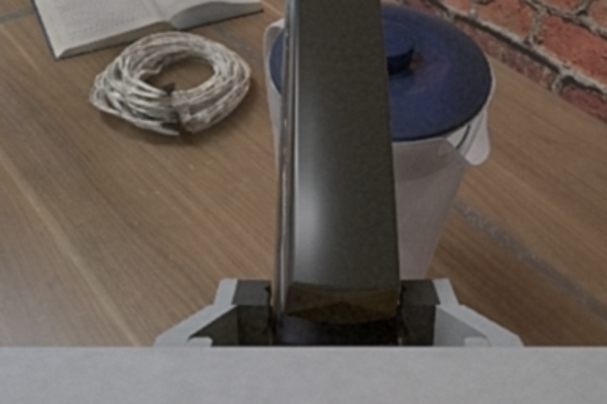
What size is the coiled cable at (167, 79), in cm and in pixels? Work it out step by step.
Physical size ≈ 15.9 cm
Edges: (116, 59), (235, 107)
Apparent size = √((235 − 116)² + (107 − 59)²) = 128 px
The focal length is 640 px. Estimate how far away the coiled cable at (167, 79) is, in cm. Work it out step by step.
Distance = focal length × physical size / apparent size = 640 × 15.9 / 128 = 79.5 cm
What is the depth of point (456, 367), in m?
0.131
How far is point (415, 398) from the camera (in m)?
0.122
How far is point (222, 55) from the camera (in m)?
0.830
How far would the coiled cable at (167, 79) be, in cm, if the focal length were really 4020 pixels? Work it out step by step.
Distance = focal length × physical size / apparent size = 4020 × 15.9 / 128 = 499.4 cm
